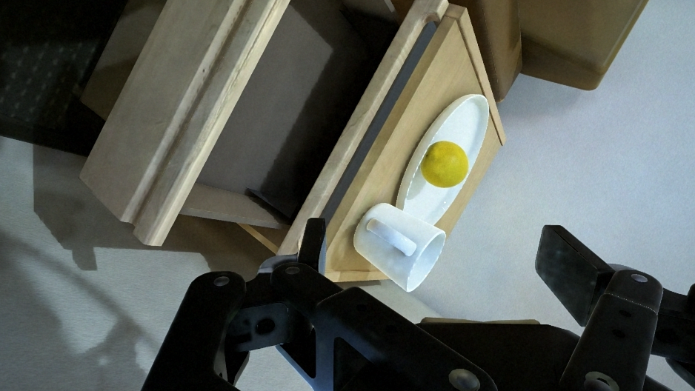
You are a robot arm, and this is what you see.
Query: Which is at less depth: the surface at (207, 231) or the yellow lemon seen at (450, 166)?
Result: Comparing how far the surface at (207, 231) and the yellow lemon seen at (450, 166) are from the camera, the nearer is the yellow lemon seen at (450, 166).
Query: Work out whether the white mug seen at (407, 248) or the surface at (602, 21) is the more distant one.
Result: In terms of distance to the camera, between the white mug seen at (407, 248) and the surface at (602, 21) the larger belongs to the surface at (602, 21).
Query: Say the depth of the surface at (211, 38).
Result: In this image, the depth of the surface at (211, 38) is roughly 35.9 cm.
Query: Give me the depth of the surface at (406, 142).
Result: The camera is separated from the surface at (406, 142) by 52.6 cm.
